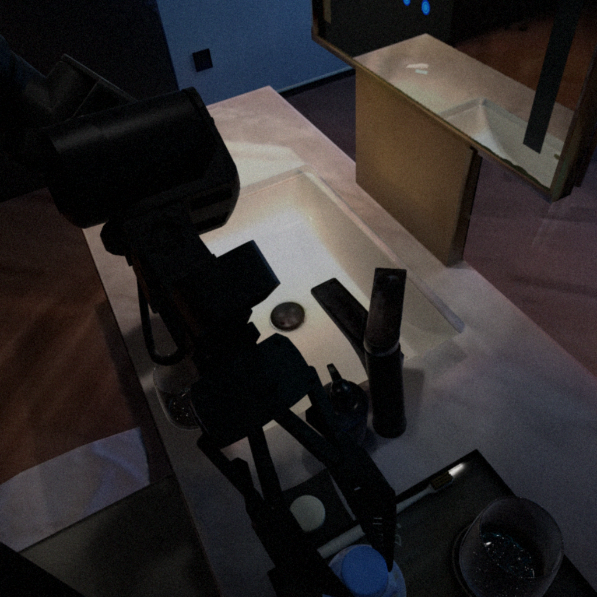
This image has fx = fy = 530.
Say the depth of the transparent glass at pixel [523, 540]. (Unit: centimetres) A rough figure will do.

approximately 53 centimeters

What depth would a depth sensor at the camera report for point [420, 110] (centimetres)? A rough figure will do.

approximately 80 centimeters

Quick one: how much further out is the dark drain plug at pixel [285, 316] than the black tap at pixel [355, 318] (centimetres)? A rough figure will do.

approximately 33 centimeters

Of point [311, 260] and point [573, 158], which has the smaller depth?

point [573, 158]

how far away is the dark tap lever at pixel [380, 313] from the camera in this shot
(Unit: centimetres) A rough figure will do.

approximately 64 centimeters

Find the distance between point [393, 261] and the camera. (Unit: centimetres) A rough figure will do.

approximately 97 centimeters

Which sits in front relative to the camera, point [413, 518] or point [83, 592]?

point [413, 518]

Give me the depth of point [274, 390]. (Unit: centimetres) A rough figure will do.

approximately 36 centimeters

